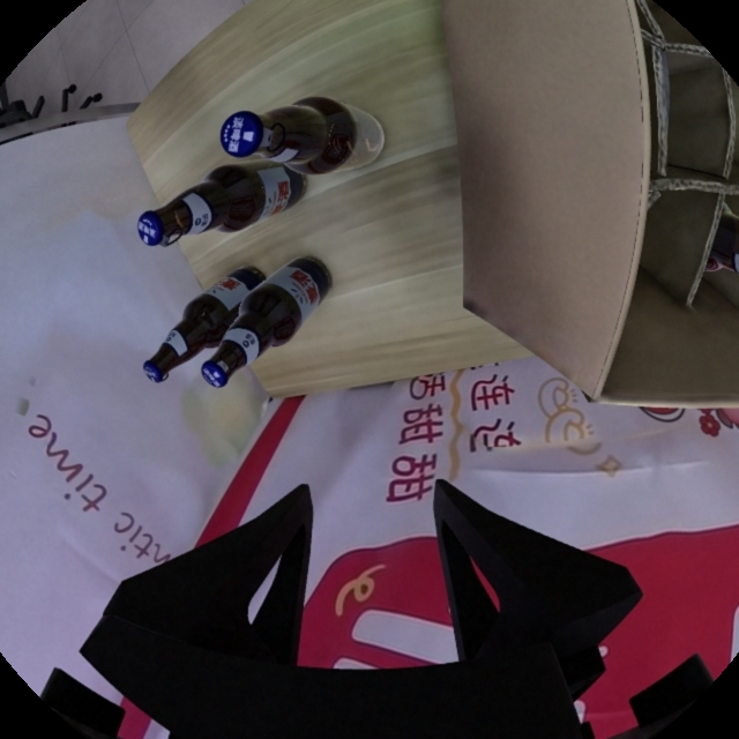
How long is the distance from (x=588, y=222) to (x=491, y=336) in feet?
1.08

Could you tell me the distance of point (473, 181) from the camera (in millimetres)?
134

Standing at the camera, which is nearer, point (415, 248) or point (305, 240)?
point (415, 248)

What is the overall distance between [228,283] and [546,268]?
37.9cm

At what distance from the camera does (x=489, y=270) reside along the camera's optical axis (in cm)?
15.4

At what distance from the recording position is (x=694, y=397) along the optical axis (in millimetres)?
103

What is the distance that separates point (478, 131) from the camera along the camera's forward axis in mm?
114

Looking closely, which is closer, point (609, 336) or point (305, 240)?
point (609, 336)

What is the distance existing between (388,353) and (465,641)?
419 millimetres

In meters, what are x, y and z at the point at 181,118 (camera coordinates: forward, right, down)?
(0.303, -0.269, -0.360)

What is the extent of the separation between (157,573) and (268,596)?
1.91 inches

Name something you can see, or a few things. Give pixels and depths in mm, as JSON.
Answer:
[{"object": "brown beer bottle", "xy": [268, 303], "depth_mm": 309}]

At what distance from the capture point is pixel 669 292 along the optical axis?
0.578ft

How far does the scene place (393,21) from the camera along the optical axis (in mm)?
195

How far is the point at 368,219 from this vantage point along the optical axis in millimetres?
357

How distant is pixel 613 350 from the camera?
0.10 metres

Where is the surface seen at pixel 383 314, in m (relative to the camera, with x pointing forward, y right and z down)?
(0.433, 0.020, -0.075)

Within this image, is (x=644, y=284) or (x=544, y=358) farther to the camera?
(x=644, y=284)
